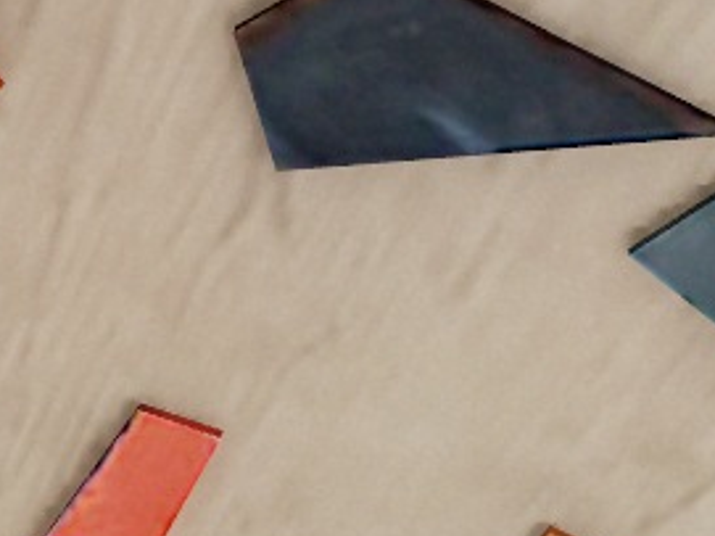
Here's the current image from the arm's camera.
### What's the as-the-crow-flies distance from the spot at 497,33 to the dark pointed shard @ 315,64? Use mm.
25

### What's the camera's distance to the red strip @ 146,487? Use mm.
275

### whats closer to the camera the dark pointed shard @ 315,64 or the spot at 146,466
dark pointed shard @ 315,64

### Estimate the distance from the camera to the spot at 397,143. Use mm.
235

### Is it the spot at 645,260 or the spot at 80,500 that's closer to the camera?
spot at 645,260

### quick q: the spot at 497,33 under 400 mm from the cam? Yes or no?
Yes

